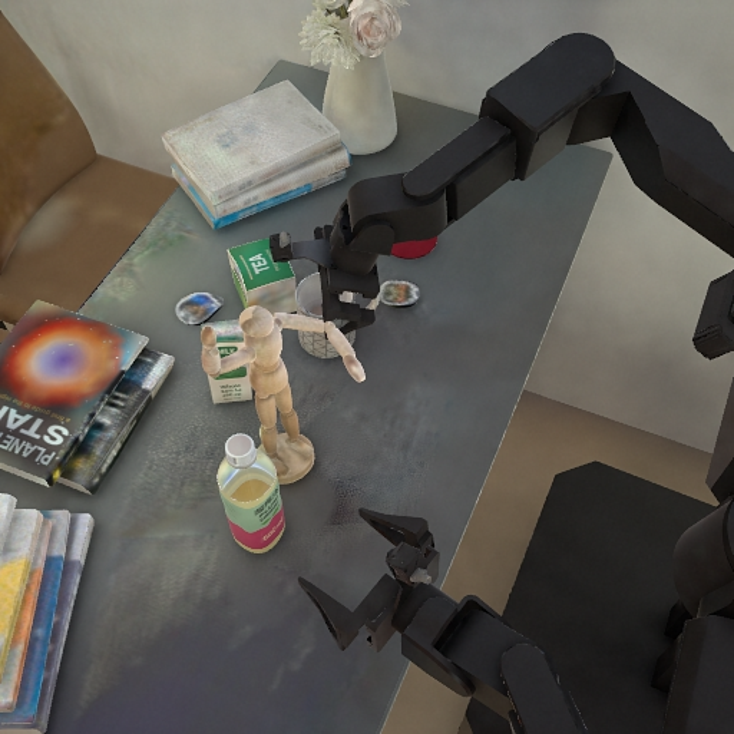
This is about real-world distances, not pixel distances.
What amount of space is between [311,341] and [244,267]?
140 millimetres

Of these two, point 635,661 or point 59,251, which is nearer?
point 635,661

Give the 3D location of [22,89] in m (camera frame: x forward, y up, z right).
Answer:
(1.678, 0.533, -0.663)

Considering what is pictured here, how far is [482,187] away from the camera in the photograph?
103.3 cm

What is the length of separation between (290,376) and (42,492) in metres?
0.344

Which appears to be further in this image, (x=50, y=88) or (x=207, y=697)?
(x=50, y=88)

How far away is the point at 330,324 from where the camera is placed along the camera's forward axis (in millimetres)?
908

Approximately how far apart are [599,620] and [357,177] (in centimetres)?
85.8

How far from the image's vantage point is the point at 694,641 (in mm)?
735

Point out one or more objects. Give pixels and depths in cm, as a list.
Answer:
- small oval disc (390, 296): 125.3 cm
- dark book (68, 347): 113.9 cm
- thick white book (245, 199): 130.4 cm
- orange book (16, 657): 90.6 cm

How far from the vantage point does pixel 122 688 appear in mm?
942

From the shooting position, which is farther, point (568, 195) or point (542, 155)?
point (568, 195)

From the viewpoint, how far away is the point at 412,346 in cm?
120.5

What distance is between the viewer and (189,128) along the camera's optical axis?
1.340 m

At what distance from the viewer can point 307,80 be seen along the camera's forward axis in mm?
1532

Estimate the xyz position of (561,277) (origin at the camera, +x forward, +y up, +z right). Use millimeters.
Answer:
(1278, 131, 284)

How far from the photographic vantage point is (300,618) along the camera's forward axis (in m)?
0.987

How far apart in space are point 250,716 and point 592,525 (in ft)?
2.868
